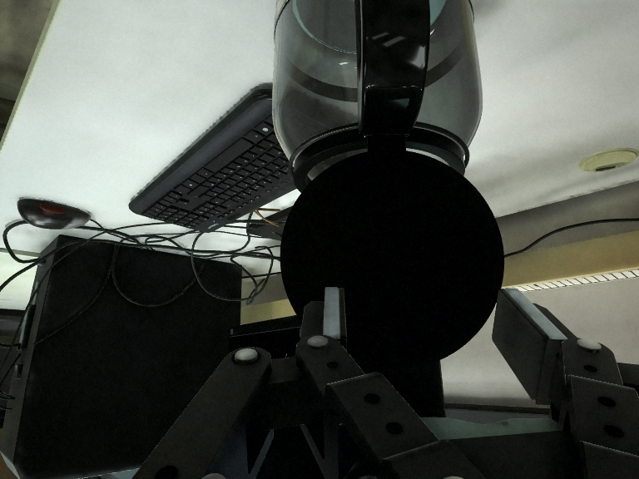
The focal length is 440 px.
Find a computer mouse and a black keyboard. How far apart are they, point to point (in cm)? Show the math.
Computer mouse: at (26, 207), depth ≈ 74.6 cm
Black keyboard: at (245, 167), depth ≈ 58.6 cm
Difference in the image plane ≈ 40.1 cm
Depth difference = 74.6 - 58.6 = 16.0 cm
Distance = sqrt(difference in the image plane^2 + depth difference^2) = sqrt(40.1^2 + 16.0^2) = 43.2 cm
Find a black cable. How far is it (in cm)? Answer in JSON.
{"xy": [611, 220], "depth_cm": 62.2}
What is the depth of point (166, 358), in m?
1.04
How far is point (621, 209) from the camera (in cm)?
72.3
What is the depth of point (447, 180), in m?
0.24
